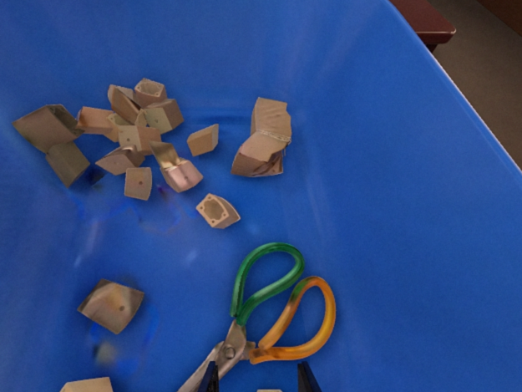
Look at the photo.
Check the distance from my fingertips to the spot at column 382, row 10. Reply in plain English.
From the fingertips, the distance to the spot at column 382, row 10 comes to 368 mm.
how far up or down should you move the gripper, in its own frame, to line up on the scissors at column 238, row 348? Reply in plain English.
The TCP, moving up or down in gripper coordinates to center on the scissors at column 238, row 348, needs to go 16 mm down.
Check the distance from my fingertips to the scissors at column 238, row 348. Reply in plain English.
From the fingertips, the distance to the scissors at column 238, row 348 comes to 67 mm.
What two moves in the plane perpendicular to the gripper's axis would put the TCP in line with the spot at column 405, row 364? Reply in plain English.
In the end effector's frame, pointing the fingers straight at the spot at column 405, row 364 calls for a shift of 128 mm right and 16 mm down.
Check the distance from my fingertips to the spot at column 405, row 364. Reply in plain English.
From the fingertips, the distance to the spot at column 405, row 364 comes to 134 mm.
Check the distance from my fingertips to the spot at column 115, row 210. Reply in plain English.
From the fingertips, the distance to the spot at column 115, row 210 comes to 241 mm.
